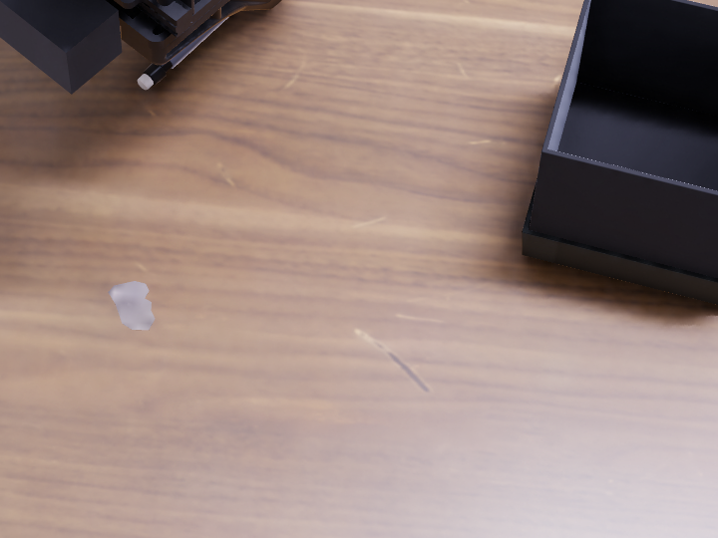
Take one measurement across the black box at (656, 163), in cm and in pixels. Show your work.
Actual span ≈ 11.3 cm
Edges: (628, 281), (697, 2)
Span in the image = sqrt((697 - 628)^2 + (281 - 2)^2) = 287 px
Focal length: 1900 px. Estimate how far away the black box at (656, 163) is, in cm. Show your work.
Distance = focal length * actual span / span in the image = 1900 * 11.3 / 287 = 74.8 cm
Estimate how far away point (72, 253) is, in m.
0.763
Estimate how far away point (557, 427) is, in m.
0.720
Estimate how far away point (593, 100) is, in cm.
79.4
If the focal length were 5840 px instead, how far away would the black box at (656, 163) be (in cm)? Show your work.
Distance = focal length * actual span / span in the image = 5840 * 11.3 / 287 = 229.9 cm
